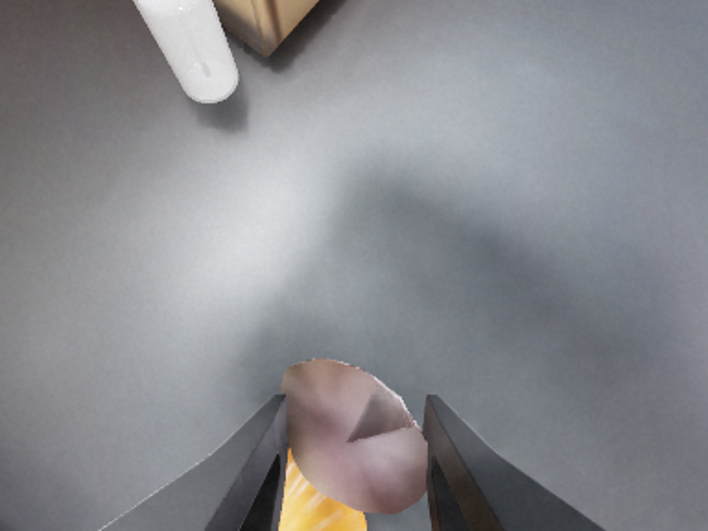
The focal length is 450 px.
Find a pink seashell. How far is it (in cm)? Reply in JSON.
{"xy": [351, 406], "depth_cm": 11.1}
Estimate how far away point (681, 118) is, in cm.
20.2
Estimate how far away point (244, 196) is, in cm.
18.8
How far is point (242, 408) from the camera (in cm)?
17.6
